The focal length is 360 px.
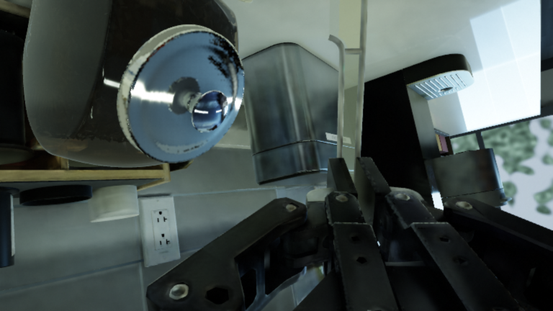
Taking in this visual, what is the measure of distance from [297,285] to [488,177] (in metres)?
0.51

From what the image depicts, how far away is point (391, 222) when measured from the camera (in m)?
0.12

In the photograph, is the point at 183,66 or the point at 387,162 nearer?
the point at 183,66

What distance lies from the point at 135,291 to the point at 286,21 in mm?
477

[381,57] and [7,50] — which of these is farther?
[381,57]

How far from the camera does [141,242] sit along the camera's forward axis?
1.965ft

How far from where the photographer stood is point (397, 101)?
801 millimetres

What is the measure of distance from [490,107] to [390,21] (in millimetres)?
1046

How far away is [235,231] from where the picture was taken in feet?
0.35

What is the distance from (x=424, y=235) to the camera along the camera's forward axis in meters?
0.10

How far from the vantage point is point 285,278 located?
0.398 feet

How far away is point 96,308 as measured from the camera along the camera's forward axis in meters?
0.52

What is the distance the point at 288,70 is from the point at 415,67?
1.161 ft

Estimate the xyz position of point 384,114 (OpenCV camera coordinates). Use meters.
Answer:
(0.246, -0.094, 0.816)

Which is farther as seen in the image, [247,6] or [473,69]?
[473,69]

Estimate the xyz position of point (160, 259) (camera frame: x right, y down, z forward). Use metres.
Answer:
(-0.196, 0.177, 0.610)

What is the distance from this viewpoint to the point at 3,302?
43.7cm
